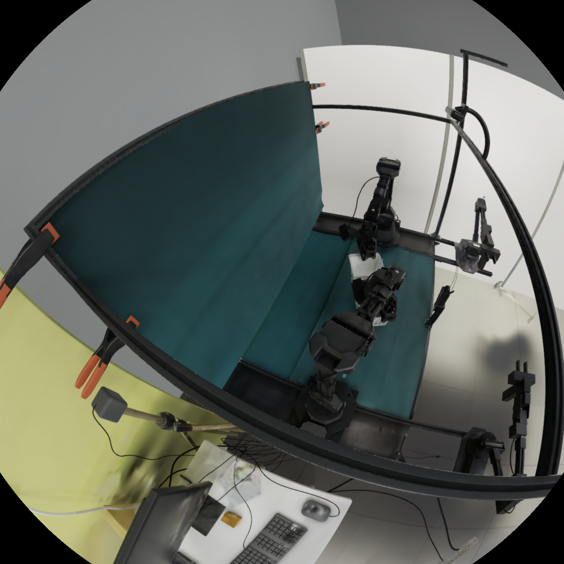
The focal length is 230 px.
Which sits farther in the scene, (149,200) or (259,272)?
(259,272)

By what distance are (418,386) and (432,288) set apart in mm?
491

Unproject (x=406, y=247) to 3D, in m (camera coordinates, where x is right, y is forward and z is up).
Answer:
(0.674, 1.140, 0.185)

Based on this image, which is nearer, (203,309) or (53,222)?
(53,222)

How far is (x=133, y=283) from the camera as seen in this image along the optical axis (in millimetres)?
439

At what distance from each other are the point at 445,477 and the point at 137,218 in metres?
0.580

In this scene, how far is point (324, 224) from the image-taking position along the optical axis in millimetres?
1395

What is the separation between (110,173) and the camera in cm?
32.1

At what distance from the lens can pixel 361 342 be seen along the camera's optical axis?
15.82 inches

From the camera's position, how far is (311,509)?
1.643 ft

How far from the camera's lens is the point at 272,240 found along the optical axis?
0.950m

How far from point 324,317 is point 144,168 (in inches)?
33.38

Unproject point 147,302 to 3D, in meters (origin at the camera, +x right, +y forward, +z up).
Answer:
(-0.313, 0.485, -0.049)

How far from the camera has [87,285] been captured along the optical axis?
336mm

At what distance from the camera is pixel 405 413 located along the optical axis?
66.1 cm

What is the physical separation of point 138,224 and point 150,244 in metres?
0.057
